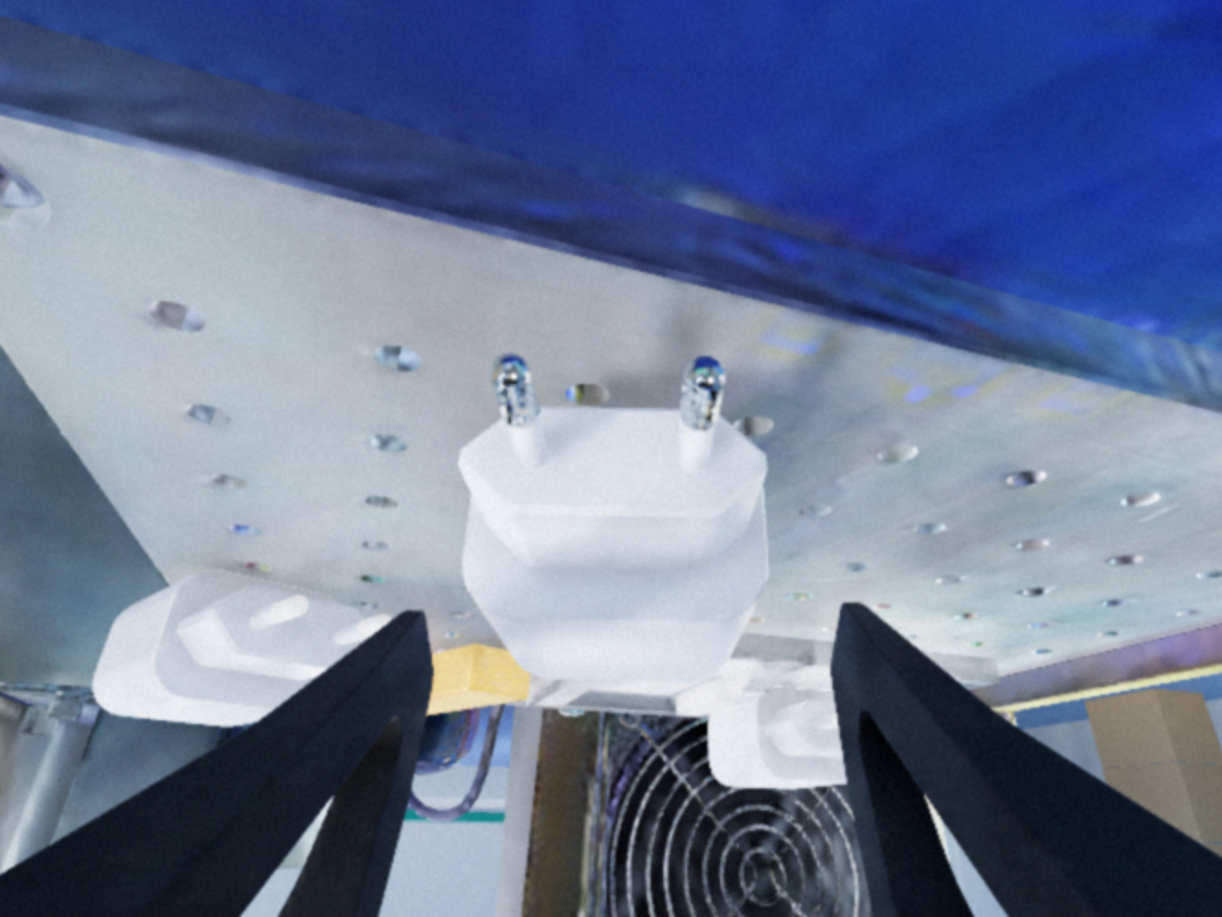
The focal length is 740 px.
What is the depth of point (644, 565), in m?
0.096
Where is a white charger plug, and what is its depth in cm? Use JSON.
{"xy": [601, 544], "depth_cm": 9.0}
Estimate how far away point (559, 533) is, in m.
0.086
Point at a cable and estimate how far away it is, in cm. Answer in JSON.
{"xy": [487, 741], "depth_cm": 35.6}
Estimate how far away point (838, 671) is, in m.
0.109
